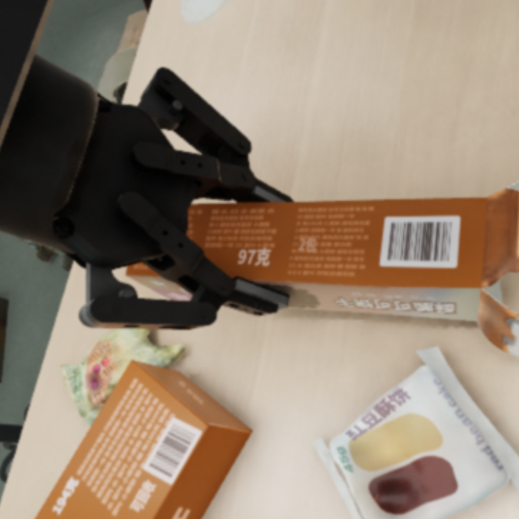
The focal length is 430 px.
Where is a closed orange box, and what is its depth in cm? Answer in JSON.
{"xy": [161, 460], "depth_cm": 29.4}
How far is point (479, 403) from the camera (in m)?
0.272
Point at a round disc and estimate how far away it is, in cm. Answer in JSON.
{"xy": [194, 3], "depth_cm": 52.0}
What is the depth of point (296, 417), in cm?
31.9
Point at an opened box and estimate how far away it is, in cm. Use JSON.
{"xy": [400, 250], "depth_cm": 22.2}
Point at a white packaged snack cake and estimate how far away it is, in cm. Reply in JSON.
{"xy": [406, 485], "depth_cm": 24.6}
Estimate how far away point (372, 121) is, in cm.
36.7
